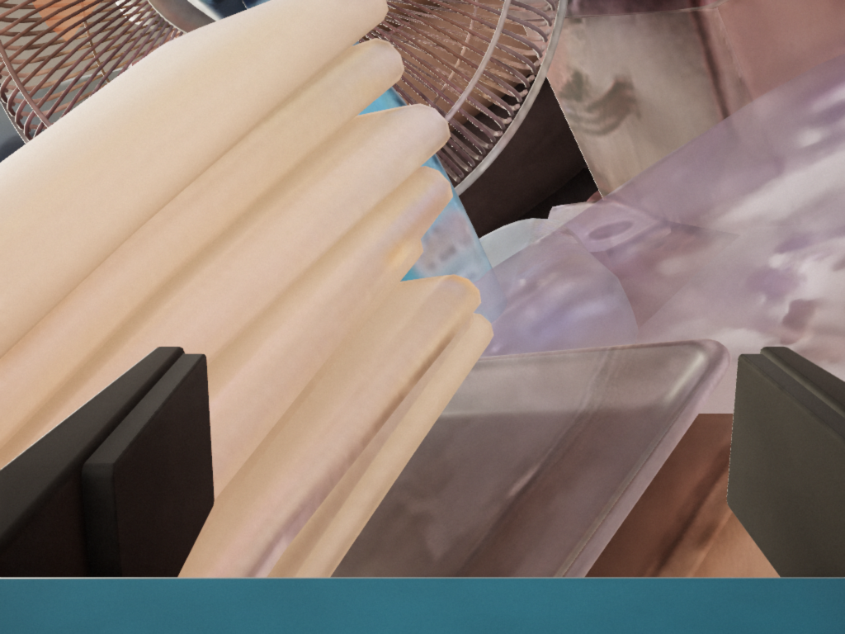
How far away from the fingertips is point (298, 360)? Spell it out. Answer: Fourteen centimetres.
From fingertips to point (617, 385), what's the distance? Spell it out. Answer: Nineteen centimetres.
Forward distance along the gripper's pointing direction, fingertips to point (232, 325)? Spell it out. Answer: Twelve centimetres.
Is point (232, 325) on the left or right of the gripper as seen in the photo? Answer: Left.
